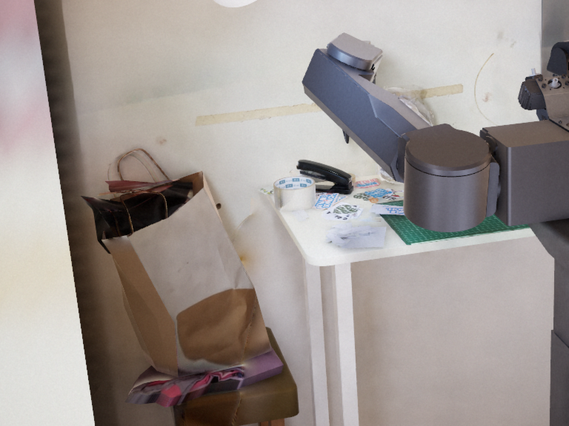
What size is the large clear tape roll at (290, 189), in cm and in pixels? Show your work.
Real size ≈ 8.0 cm
Edge pixels: (274, 195), (315, 192)
Size in pixels = √((315 - 274)² + (195 - 192)²) = 41 px
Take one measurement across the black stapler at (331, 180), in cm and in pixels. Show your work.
Real size ≈ 11.2 cm
Edge pixels: (300, 172), (354, 186)
Size in pixels = √((354 - 300)² + (186 - 172)²) = 56 px
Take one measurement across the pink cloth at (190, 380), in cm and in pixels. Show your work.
Real size ≈ 29.6 cm
Edge pixels: (130, 390), (282, 367)
Size in pixels = √((282 - 130)² + (390 - 367)²) = 154 px
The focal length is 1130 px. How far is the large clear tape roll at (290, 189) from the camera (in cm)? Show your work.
Distance = focal length × real size / size in pixels = 1130 × 8.0 / 41 = 220.5 cm
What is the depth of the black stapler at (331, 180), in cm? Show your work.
Distance = focal length × real size / size in pixels = 1130 × 11.2 / 56 = 226.0 cm
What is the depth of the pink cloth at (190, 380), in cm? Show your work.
Distance = focal length × real size / size in pixels = 1130 × 29.6 / 154 = 217.2 cm
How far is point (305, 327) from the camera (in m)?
2.454
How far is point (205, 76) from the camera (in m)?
2.229
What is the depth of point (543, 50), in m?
2.350
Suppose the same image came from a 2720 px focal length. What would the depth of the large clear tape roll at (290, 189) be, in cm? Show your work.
Distance = focal length × real size / size in pixels = 2720 × 8.0 / 41 = 530.7 cm
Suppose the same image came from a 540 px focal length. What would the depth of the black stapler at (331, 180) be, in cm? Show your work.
Distance = focal length × real size / size in pixels = 540 × 11.2 / 56 = 108.0 cm
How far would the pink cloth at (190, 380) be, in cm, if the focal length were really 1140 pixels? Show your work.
Distance = focal length × real size / size in pixels = 1140 × 29.6 / 154 = 219.1 cm
